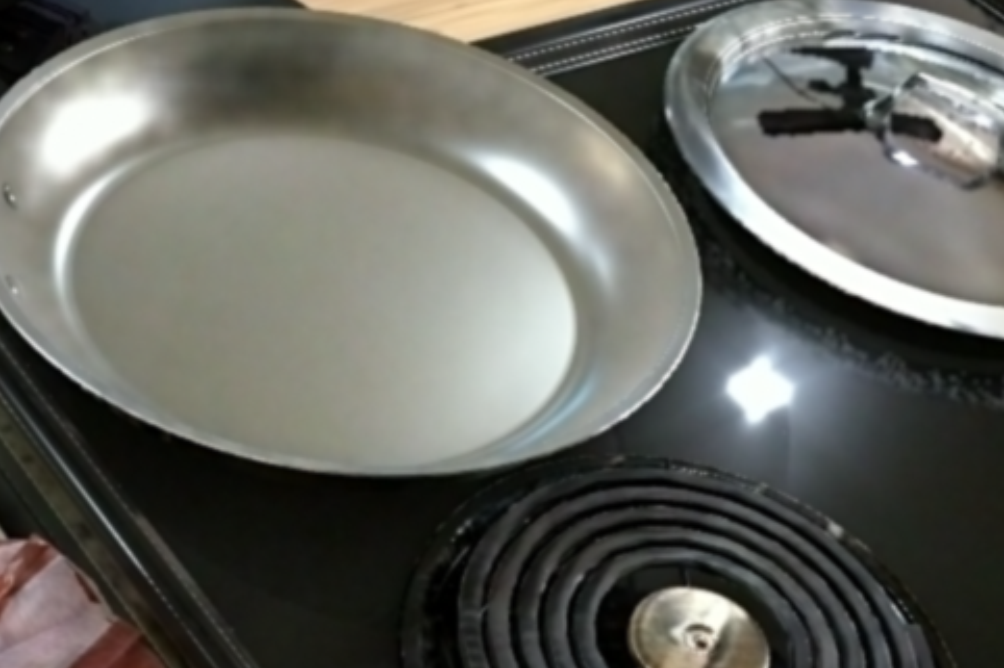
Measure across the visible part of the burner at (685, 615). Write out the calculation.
Actual size ≈ 18.3 cm
Opposite edges: (458, 615), (899, 615)
Size in pixels = 899 - 458 = 441 px
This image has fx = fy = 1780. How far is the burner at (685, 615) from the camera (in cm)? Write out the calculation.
Depth = focal length · actual size / size in pixels = 1780 · 18.3 / 441 = 73.9 cm
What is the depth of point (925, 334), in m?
0.899
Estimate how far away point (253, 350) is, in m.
0.750
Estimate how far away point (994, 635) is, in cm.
75.1
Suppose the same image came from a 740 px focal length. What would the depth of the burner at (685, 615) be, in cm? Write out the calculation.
Depth = focal length · actual size / size in pixels = 740 · 18.3 / 441 = 30.7 cm
